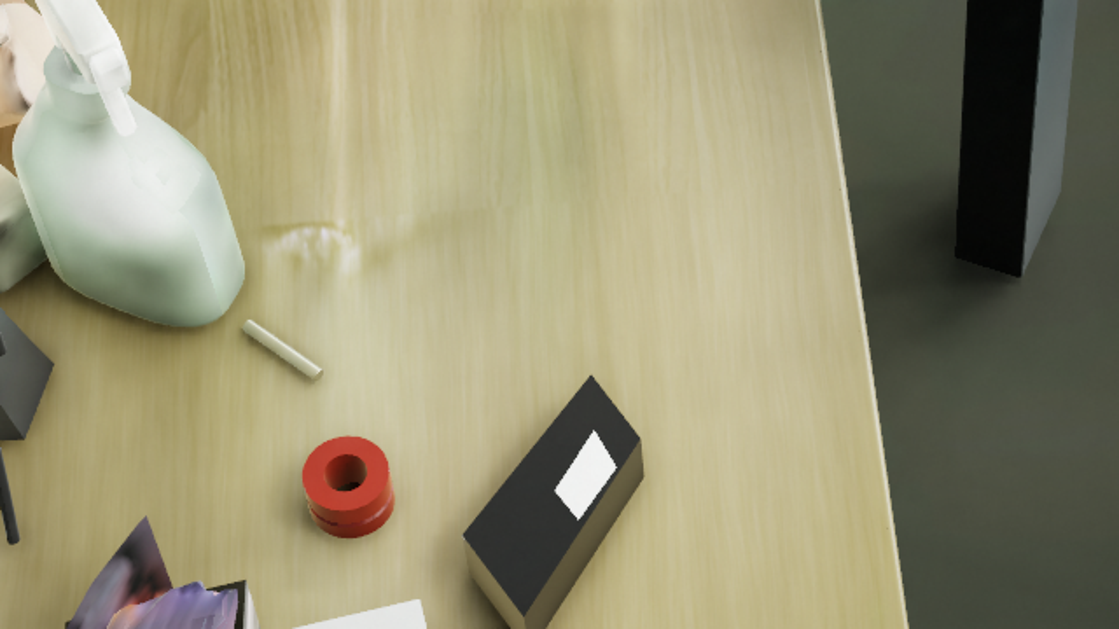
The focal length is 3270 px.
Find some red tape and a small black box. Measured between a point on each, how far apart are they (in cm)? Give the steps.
Red tape: pixel (336, 458), depth ≈ 179.1 cm
Small black box: pixel (544, 556), depth ≈ 173.3 cm
Offset across the image ≈ 12.4 cm
Depth offset = 179.1 − 173.3 = 5.8 cm
Straight-line distance = √(offset across the image² + depth offset²) = √(12.4² + 5.8²) = 13.7 cm
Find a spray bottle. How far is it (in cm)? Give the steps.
Pixel: (130, 243)
Edge pixels: (33, 221), (204, 157)
Size in pixels = √((204 − 33)² + (221 − 157)²) = 183 px
Real size ≈ 10.8 cm
Distance from the camera = focal length × real size / size in pixels = 3270 × 10.8 / 183 = 193.0 cm
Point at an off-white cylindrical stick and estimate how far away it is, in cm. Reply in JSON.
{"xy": [278, 350], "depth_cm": 186.0}
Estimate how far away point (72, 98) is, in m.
1.747
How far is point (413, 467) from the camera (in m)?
1.818
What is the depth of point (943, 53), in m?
2.873
